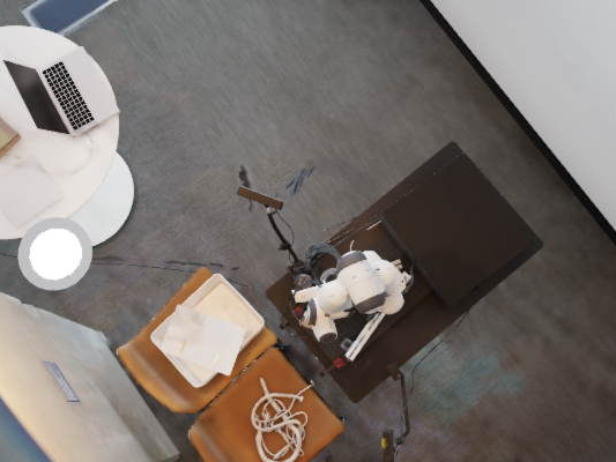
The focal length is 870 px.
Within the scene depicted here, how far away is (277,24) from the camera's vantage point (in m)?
4.657

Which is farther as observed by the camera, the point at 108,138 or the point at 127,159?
the point at 127,159

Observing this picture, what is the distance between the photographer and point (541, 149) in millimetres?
4521

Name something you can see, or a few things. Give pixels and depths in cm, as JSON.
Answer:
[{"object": "brown leather chair", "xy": [212, 442], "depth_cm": 339.7}, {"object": "white board lid", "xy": [215, 336], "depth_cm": 343.9}, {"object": "laptop", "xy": [45, 97], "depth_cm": 339.9}]

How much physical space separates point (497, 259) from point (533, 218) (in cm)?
100.5

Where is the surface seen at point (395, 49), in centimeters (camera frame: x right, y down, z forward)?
(47.0, -97.4, 464.4)

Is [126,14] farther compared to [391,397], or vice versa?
[126,14]

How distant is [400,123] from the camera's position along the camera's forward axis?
4564 mm

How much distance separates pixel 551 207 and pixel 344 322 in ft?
4.931

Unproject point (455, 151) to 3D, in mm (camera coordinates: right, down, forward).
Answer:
(642, -344, 3771)

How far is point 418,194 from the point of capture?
3.610 metres

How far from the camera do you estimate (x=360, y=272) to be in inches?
114.17

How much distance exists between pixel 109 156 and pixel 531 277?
87.90 inches

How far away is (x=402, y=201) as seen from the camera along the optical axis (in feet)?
11.819

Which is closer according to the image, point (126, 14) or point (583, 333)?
point (583, 333)

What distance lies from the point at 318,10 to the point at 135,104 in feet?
3.618

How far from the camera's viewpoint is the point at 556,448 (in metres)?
4.254

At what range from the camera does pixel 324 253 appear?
144.44 inches
